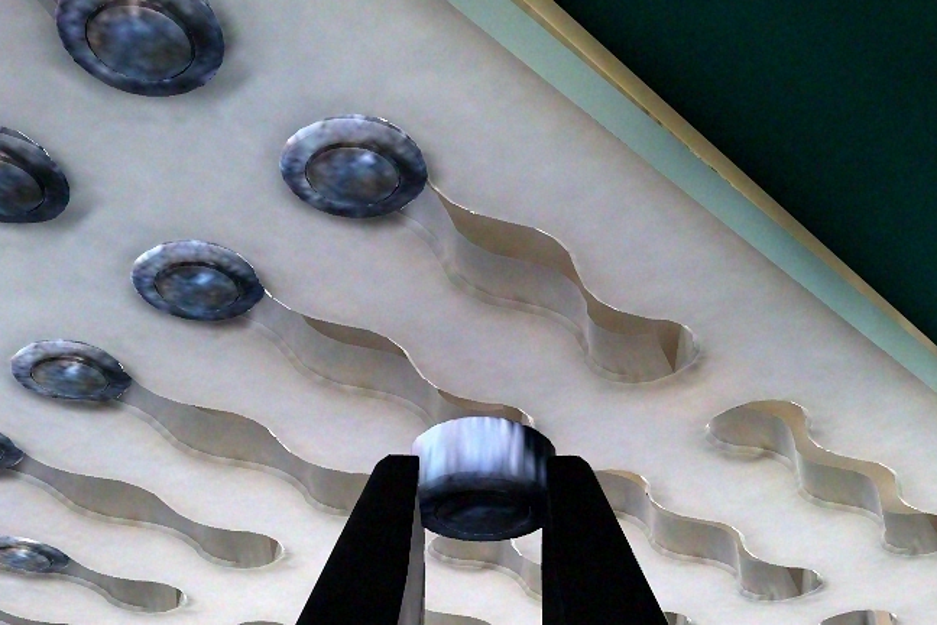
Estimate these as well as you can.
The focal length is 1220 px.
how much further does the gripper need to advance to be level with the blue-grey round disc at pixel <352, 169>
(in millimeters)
16 mm.
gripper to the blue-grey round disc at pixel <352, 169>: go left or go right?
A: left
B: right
A
